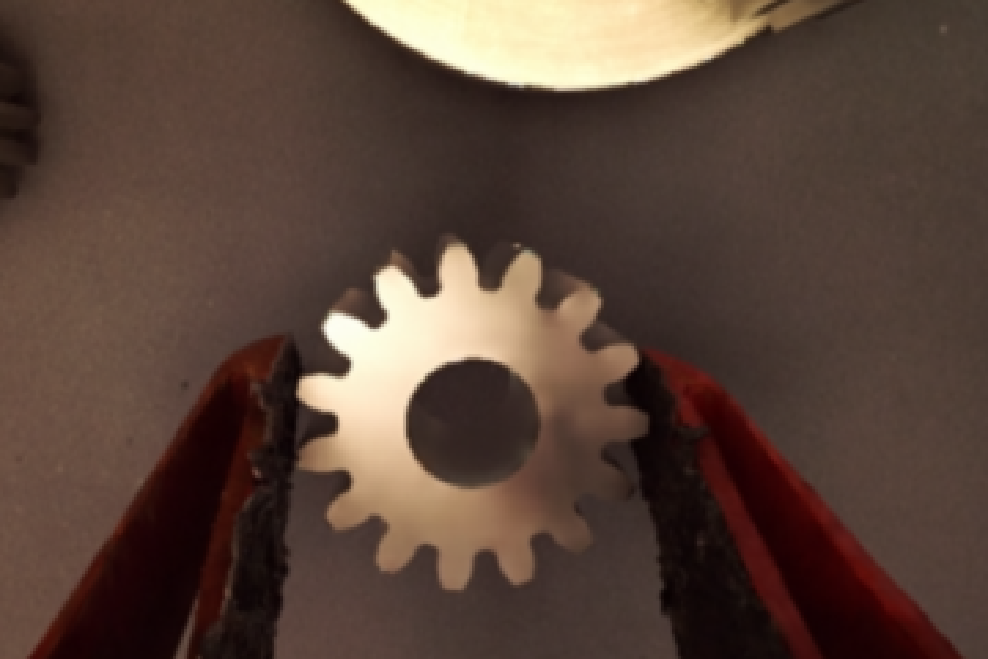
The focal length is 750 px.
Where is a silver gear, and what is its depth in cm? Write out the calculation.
Pixel: (413, 451)
Endpoints: (338, 299), (578, 509)
Apparent span = sqrt((578 - 338)**2 + (509 - 299)**2) = 319 px
Physical span ~ 3.9 cm
Depth = focal length * physical span / apparent span = 750 * 3.9 / 319 = 9.2 cm
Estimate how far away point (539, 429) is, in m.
0.09
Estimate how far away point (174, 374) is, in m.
0.16
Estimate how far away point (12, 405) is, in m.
0.16
